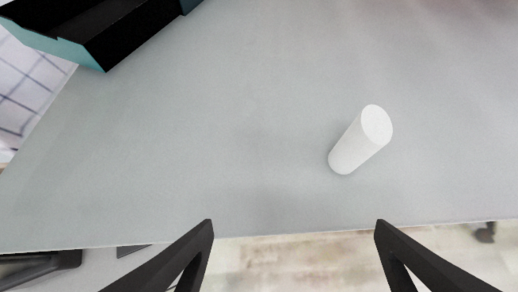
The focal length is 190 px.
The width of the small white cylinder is 1.3 inches.
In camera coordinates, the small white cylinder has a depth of 6.0 inches.
